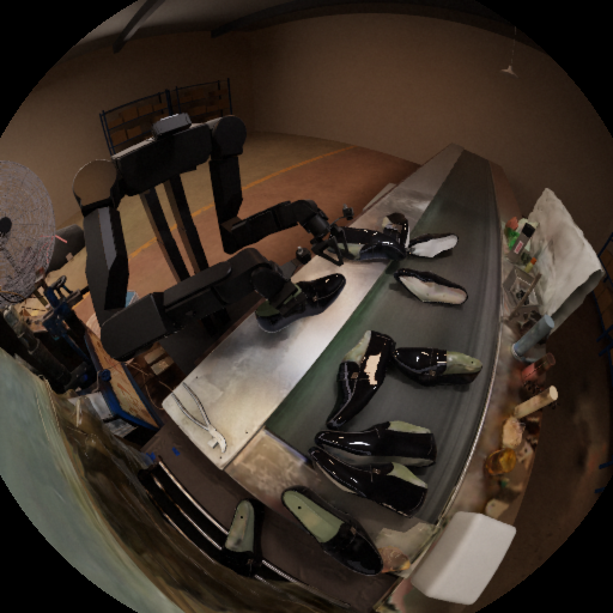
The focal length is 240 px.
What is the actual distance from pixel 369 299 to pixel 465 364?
34.9 centimetres

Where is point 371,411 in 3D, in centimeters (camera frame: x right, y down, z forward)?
(15.4, 24.8, 52.0)

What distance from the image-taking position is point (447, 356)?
516 millimetres

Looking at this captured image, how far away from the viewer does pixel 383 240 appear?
738 mm

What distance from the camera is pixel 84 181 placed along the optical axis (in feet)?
1.05

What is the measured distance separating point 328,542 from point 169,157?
0.89 m

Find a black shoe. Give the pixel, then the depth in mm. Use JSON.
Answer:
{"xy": [315, 516], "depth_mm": 298}

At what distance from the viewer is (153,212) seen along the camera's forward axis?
61.7cm

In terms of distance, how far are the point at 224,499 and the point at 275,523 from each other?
13.3cm

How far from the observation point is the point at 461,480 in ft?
1.24

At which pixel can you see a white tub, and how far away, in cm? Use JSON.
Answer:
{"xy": [454, 534], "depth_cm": 26.5}

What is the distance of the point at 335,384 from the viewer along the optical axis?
56.4cm

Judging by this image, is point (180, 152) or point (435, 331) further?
point (435, 331)

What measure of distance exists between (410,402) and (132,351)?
0.63 m

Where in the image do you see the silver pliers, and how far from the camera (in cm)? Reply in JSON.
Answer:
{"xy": [219, 439], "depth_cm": 42.7}

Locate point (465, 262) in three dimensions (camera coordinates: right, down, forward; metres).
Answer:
(0.684, -0.188, 0.872)

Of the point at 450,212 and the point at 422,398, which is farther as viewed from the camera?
the point at 450,212

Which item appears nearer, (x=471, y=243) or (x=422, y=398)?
(x=422, y=398)

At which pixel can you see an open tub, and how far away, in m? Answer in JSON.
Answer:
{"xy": [520, 278], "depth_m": 0.820}

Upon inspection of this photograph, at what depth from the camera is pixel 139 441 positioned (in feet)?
2.25

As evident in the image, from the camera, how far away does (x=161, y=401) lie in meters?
1.17
